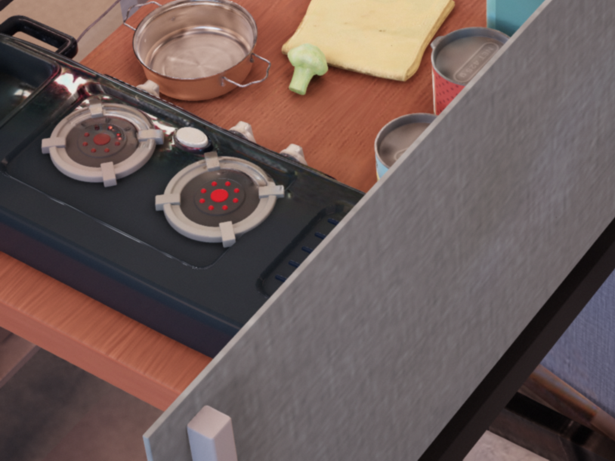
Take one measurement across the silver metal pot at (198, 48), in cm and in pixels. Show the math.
Actual size ≈ 9.8 cm
Opposite edges: (139, 62), (255, 24)
Apparent size = √((255 − 139)² + (62 − 24)²) = 122 px
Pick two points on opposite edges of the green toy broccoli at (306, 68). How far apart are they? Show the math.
Actual size ≈ 2.7 cm
Opposite edges: (294, 69), (327, 68)
Apparent size = √((327 − 294)² + (69 − 68)²) = 33 px
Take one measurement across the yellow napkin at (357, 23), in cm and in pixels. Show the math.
Actual size ≈ 10.6 cm
Opposite edges: (306, 12), (431, 40)
Apparent size = √((431 − 306)² + (40 − 12)²) = 128 px
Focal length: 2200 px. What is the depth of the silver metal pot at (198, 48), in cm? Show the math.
Depth = focal length × actual size ÷ apparent size = 2200 × 9.8 ÷ 122 = 176.7 cm
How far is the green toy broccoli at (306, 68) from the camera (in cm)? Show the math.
Depth = focal length × actual size ÷ apparent size = 2200 × 2.7 ÷ 33 = 180.0 cm
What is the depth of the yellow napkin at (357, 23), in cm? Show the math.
Depth = focal length × actual size ÷ apparent size = 2200 × 10.6 ÷ 128 = 182.2 cm
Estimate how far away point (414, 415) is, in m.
1.557
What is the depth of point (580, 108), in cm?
160.7
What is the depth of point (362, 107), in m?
1.718
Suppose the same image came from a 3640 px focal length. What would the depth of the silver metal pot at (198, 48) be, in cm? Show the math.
Depth = focal length × actual size ÷ apparent size = 3640 × 9.8 ÷ 122 = 292.4 cm
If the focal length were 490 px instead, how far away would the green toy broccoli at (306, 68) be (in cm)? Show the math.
Depth = focal length × actual size ÷ apparent size = 490 × 2.7 ÷ 33 = 40.1 cm
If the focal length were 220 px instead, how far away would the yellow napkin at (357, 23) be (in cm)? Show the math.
Depth = focal length × actual size ÷ apparent size = 220 × 10.6 ÷ 128 = 18.2 cm
